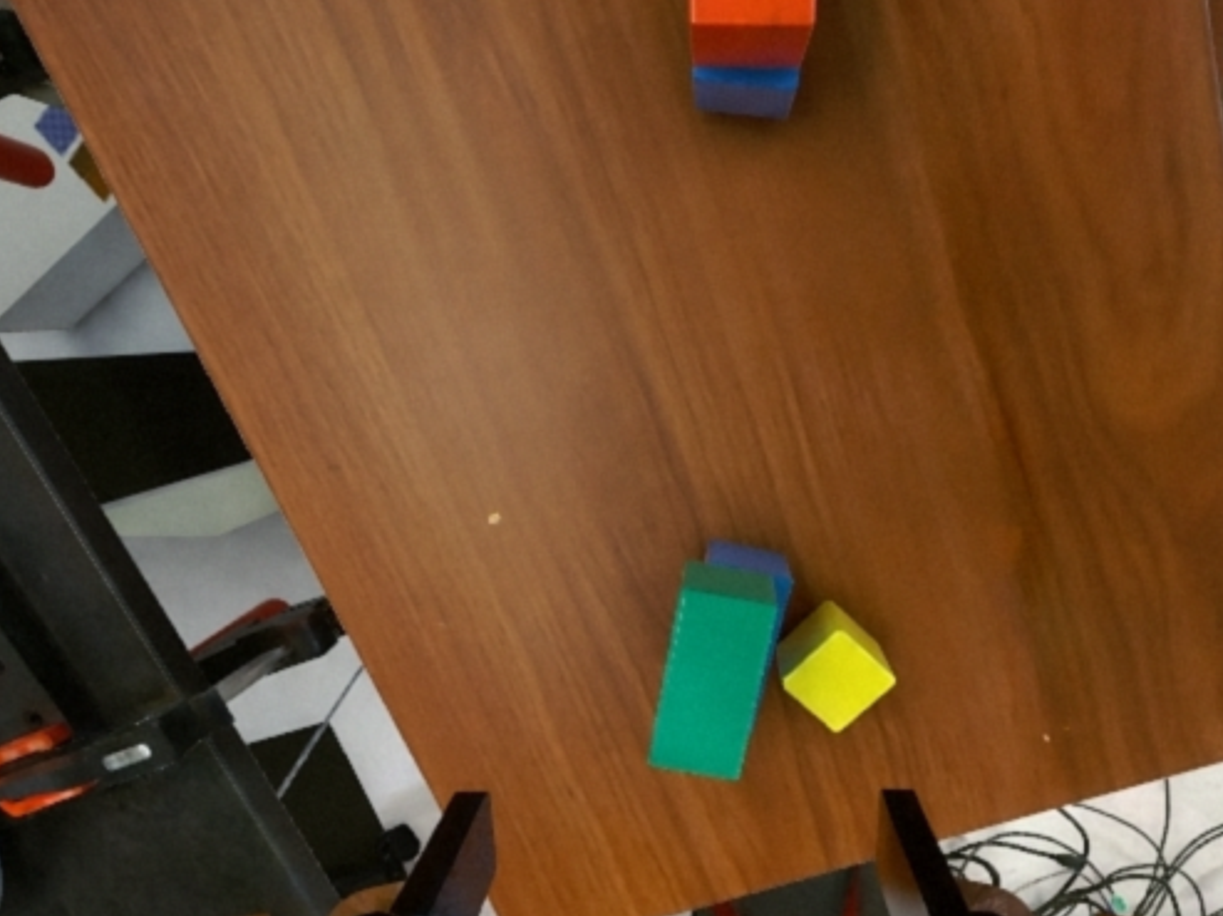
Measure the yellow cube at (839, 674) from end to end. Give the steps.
Actual size ≈ 3.9 cm
Endpoints: (794, 629), (869, 704)
Size in pixels = √((869 − 794)² + (704 − 629)²) = 106 px
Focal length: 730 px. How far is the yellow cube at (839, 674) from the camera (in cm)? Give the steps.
Distance from the camera = focal length × actual size / size in pixels = 730 × 3.9 / 106 = 26.9 cm
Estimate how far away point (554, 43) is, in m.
0.223
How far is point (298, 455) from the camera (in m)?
0.261
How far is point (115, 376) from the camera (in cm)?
42.9
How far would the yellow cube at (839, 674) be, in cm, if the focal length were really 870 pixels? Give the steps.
Distance from the camera = focal length × actual size / size in pixels = 870 × 3.9 / 106 = 32.0 cm
